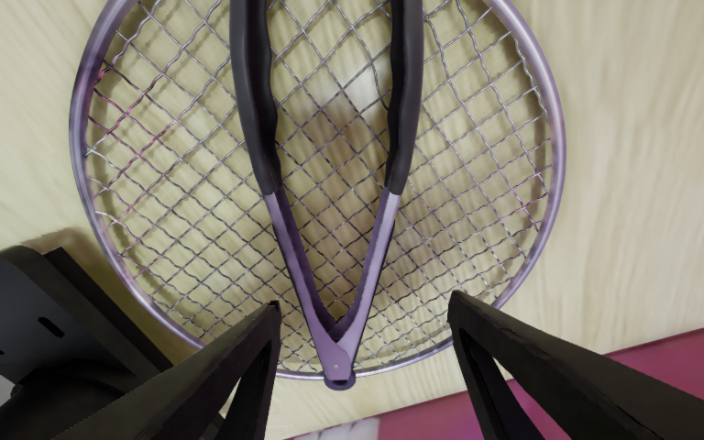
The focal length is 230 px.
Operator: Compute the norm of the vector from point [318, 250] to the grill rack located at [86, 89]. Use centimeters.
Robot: 13.2 cm
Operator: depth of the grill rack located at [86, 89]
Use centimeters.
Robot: 10.3 cm
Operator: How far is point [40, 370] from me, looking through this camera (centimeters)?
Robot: 13.6 cm
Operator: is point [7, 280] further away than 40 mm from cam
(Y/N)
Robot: Y
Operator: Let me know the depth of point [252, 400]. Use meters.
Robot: 0.073 m
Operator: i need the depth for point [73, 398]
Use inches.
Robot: 4.8 in
